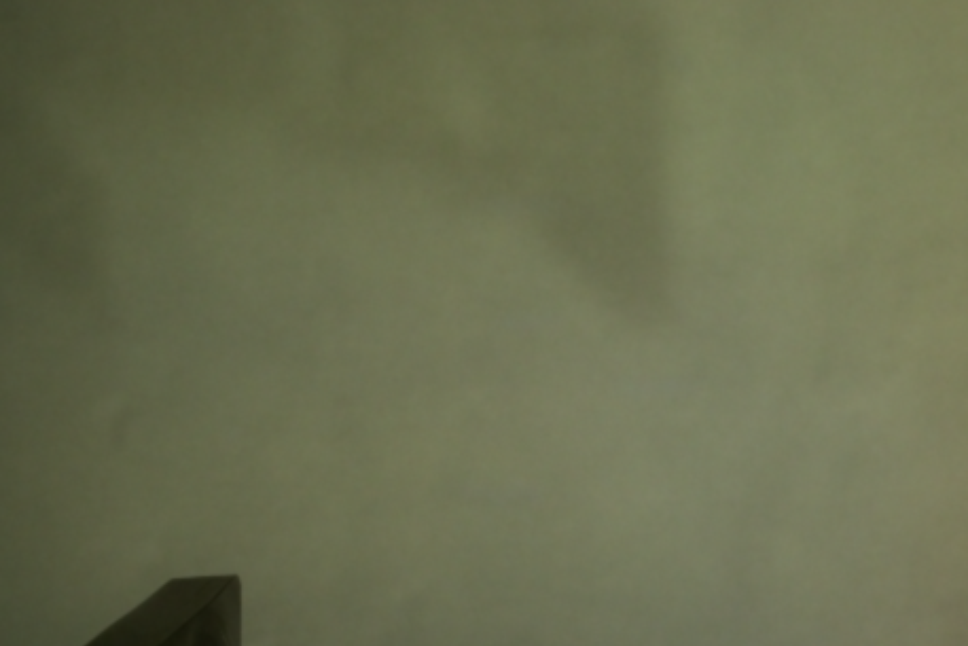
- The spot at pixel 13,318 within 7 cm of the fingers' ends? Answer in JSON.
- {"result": false}
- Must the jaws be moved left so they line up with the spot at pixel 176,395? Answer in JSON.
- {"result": true}
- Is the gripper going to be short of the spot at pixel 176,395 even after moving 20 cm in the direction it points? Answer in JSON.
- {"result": false}
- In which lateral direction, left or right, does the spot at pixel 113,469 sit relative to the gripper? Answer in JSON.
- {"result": "left"}
